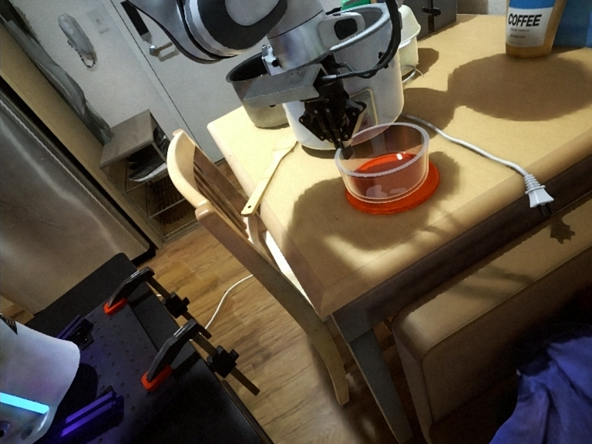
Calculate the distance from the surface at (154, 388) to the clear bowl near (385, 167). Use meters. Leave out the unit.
0.506

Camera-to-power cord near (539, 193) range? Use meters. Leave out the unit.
0.460

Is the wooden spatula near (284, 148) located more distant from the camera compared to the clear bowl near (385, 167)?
Yep

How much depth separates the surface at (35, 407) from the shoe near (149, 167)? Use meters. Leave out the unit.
1.455

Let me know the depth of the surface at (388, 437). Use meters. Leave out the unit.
0.967

